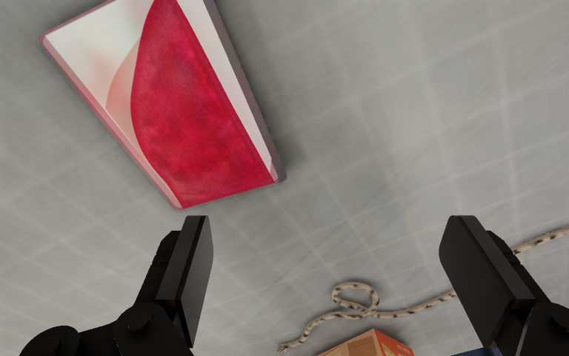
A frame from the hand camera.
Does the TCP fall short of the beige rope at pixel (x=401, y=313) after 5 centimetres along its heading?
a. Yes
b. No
a. Yes
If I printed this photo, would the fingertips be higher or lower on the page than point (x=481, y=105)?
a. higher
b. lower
b. lower
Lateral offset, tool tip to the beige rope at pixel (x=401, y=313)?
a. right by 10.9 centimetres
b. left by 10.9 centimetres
a. right by 10.9 centimetres
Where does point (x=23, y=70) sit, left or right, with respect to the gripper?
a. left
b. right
a. left
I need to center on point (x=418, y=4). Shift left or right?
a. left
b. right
b. right
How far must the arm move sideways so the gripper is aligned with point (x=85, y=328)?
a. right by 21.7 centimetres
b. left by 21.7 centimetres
b. left by 21.7 centimetres
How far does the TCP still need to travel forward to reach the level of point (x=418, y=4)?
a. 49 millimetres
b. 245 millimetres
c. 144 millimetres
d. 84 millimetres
d. 84 millimetres
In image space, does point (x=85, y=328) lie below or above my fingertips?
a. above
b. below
b. below
